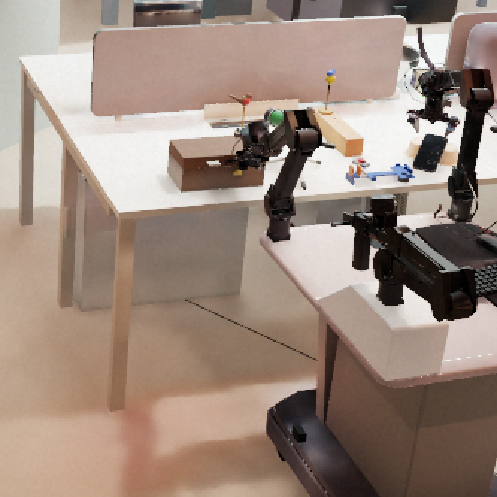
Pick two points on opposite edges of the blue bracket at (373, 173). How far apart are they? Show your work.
Physical span ≈ 23.1 cm
Edges: (345, 174), (413, 172)
Span in the image = √((413 − 345)² + (174 − 172)²) = 68 px
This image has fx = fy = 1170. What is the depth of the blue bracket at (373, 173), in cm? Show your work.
Distance = focal length × physical span / span in the image = 1170 × 23.1 / 68 = 397.5 cm
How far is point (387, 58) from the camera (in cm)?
438.3
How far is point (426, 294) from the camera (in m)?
2.664
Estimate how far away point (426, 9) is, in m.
4.972
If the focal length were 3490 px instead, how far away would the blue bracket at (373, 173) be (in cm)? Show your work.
Distance = focal length × physical span / span in the image = 3490 × 23.1 / 68 = 1185.6 cm
